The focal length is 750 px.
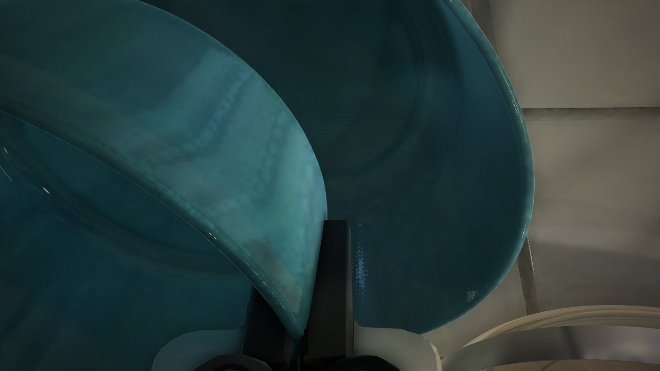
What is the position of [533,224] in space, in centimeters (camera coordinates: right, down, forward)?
(5.4, 1.0, 20.0)

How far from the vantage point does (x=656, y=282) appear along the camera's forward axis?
0.202 metres

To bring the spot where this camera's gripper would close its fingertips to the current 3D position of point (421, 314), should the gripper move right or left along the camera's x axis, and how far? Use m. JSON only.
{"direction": "right", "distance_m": 0.026}

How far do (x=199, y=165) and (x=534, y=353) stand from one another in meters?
0.125

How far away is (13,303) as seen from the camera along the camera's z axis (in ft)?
0.543

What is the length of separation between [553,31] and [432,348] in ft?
0.262

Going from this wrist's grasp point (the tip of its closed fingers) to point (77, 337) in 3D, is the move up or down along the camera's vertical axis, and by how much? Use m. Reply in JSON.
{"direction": "down", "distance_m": 0.019}

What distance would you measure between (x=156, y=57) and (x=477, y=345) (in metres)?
0.137

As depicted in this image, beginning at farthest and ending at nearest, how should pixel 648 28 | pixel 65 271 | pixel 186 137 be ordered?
1. pixel 65 271
2. pixel 648 28
3. pixel 186 137

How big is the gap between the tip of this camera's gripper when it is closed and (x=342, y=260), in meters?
0.019

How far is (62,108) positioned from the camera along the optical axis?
0.294ft

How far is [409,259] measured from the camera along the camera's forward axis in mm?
189

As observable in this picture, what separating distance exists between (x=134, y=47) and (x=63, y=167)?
0.068m

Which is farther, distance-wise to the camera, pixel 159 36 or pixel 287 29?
pixel 287 29

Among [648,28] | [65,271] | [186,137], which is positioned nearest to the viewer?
[186,137]

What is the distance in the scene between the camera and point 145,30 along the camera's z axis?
11.2 centimetres

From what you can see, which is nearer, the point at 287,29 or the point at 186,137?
the point at 186,137

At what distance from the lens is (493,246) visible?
0.158 m

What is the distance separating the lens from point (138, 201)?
166 millimetres

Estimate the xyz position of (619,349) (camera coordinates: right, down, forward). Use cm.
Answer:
(7.0, 3.9, 18.2)

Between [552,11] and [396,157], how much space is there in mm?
56

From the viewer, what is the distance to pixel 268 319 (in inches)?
4.24

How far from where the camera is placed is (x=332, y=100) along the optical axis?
0.604 ft

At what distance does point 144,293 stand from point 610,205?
114mm

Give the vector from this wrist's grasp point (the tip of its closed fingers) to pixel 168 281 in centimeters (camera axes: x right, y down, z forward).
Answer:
(-3.3, 0.7, 3.6)

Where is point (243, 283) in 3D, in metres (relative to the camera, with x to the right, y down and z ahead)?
(-0.019, 0.022, 0.167)
